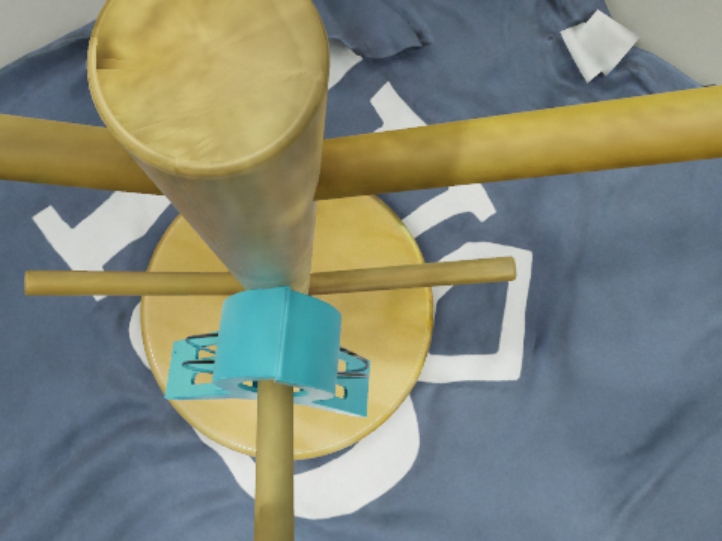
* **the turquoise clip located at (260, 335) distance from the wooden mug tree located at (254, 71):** 0.11 meters
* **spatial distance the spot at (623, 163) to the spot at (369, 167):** 0.03 meters
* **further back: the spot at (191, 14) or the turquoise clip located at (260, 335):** The turquoise clip located at (260, 335)
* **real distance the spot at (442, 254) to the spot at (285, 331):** 0.26 meters
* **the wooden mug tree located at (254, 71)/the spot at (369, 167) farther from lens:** The spot at (369, 167)
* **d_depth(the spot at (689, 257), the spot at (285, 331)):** 0.26 meters
